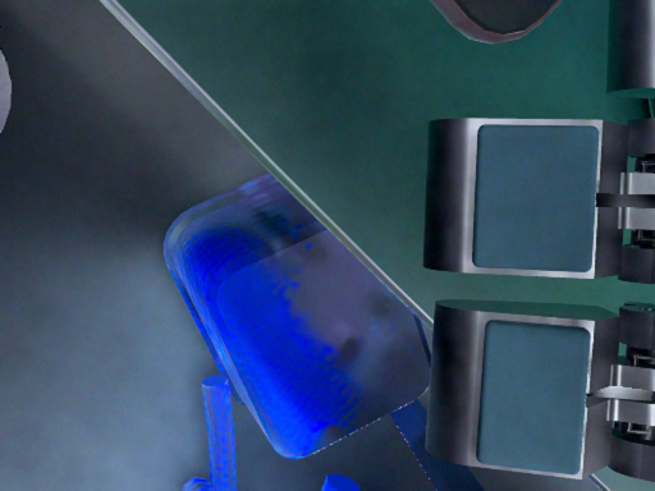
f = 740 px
What depth would a depth sensor at the camera report for the blue stool at (215,404), in cm? A rough figure will do. Leave out the unit.
99
How far off is the surface at (514,320) from whoever took this picture, in cm? A rough figure will do. Leave out the unit.
11
The surface at (438,32) vs the surface at (512,393): is the first one farther from the camera? Return a boolean.
true
